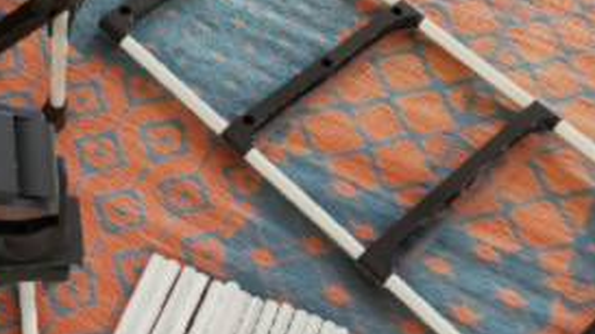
> Verify: point (347, 245) has smaller depth from the camera than point (408, 18). (yes/no)
Yes
> distance from camera to the short white rod at (27, 311)? [centimetres]
106.4 cm
> From where this photo was taken, how far away is point (223, 136)? [centimetres]
121.4 cm
> how far between the short white rod at (27, 311) and the long white rod at (173, 332)
[centimetres]
13.6 cm
